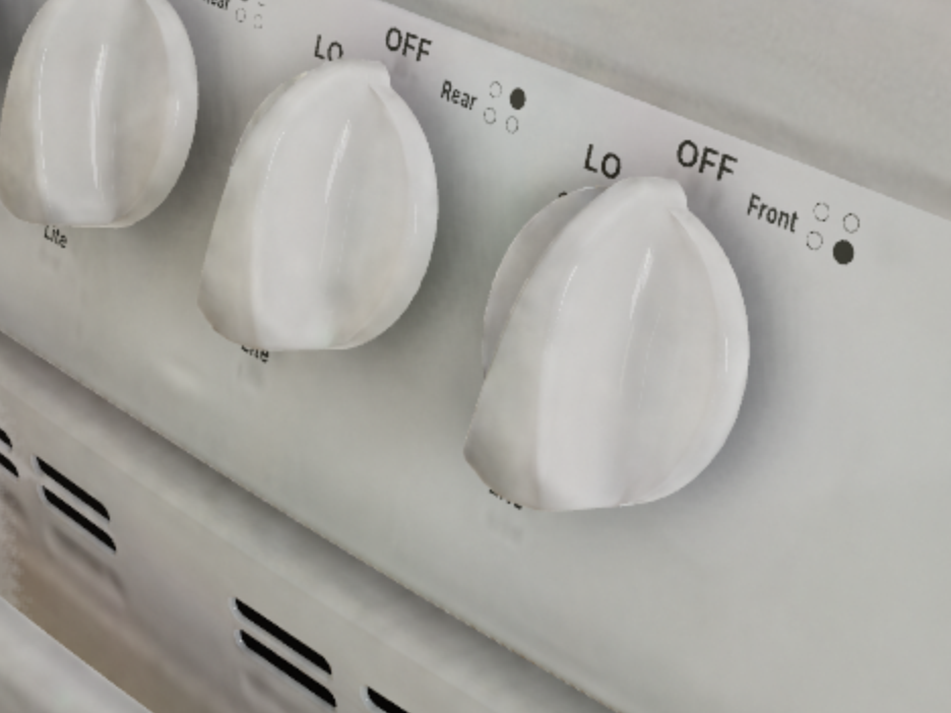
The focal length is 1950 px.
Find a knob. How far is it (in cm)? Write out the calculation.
Position in the image: (116, 51)
Edge pixels: (8, 84), (196, 111)
Span in pixels = sqrt((196 - 8)^2 + (111 - 84)^2) = 190 px
Actual span ≈ 3.7 cm
Distance = focal length * actual span / span in pixels = 1950 * 3.7 / 190 = 38.0 cm
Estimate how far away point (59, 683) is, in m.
0.380
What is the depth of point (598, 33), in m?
0.325
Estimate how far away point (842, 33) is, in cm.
29.4
